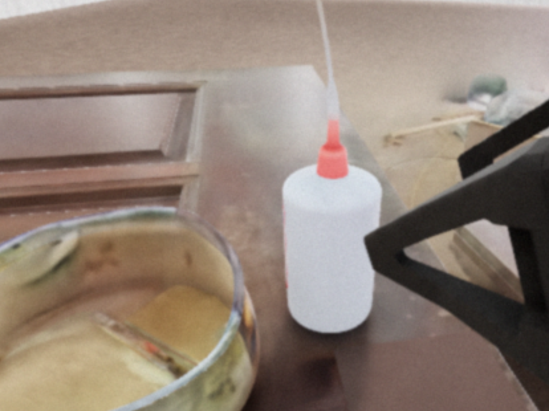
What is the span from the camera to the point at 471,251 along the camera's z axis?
1.26m

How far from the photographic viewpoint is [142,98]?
0.72 metres

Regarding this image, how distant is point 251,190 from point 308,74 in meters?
0.42

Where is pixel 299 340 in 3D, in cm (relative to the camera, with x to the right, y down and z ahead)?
(1.5, 7.9, 27.8)

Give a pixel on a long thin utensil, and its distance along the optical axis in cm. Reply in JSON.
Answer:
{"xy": [126, 336], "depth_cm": 28.1}

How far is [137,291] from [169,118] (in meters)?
0.36

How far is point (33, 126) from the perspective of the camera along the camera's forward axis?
2.068 feet

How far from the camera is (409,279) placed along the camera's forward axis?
0.16 meters

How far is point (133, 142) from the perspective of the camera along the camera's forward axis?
1.880 feet

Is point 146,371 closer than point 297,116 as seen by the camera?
Yes

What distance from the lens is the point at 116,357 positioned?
0.27m

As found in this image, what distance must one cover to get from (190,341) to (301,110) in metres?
0.43

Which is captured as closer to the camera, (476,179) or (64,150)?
(476,179)

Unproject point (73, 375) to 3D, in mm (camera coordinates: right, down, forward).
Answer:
(-103, 89, 255)

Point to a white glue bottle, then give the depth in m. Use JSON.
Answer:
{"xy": [324, 277], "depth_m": 0.256}

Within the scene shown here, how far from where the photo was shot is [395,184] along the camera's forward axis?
212.2 cm

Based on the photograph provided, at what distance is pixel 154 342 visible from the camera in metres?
0.28

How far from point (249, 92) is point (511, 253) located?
0.82 meters

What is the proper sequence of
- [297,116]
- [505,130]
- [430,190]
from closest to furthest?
[505,130], [297,116], [430,190]
